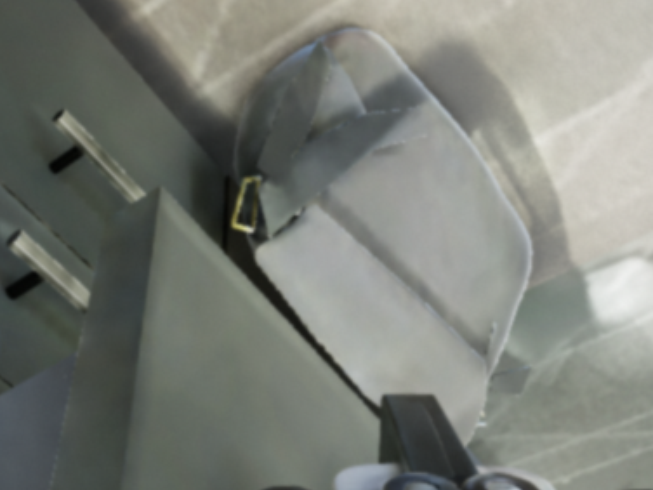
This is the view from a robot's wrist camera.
The grey container seen at <362, 165> is how far from the camera (centimeters)?
86.7 centimeters

Which is farther away in this picture, the spot at <384, 148> or the spot at <603, 452>?
The spot at <603, 452>

Which is closer to the camera if you compare the spot at <422, 461> and the spot at <448, 176>?
The spot at <422, 461>

Quick one: the spot at <68, 79> or the spot at <146, 447>, which is farther out from the camera?
The spot at <68, 79>

From the spot at <146, 447>, how far is the grey container seen at <362, 165> (centimeters)?
71.1 centimeters

What's the depth to the spot at <277, 141> (centimeters)?
75.6 centimeters

